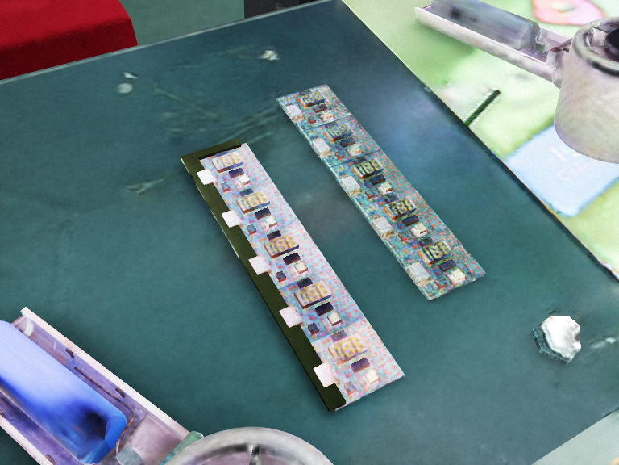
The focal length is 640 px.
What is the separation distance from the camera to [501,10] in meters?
0.356

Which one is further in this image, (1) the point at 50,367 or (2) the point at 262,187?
(2) the point at 262,187

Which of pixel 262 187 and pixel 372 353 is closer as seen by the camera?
pixel 372 353

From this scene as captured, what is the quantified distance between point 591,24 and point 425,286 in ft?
0.522

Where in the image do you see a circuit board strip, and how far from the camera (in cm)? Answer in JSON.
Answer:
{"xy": [332, 349], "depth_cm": 25.0}

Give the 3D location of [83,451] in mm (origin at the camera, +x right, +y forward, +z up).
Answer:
(-69, 196, -67)

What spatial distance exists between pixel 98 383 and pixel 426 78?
239 mm

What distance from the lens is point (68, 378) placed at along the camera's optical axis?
0.211 metres

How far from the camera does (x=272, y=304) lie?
0.261 meters

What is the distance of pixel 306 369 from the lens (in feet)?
0.800

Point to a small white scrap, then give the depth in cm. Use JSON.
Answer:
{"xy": [564, 344], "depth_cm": 25.9}

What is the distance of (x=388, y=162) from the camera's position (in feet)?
1.049

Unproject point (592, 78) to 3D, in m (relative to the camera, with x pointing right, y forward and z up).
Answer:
(0.130, 0.296, 0.070)

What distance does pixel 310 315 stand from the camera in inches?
10.31

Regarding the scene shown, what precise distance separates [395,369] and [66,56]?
74.5 cm

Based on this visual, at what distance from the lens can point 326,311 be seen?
262 millimetres

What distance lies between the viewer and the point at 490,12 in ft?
1.171

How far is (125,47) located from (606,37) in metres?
0.708

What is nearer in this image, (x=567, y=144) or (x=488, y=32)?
(x=567, y=144)
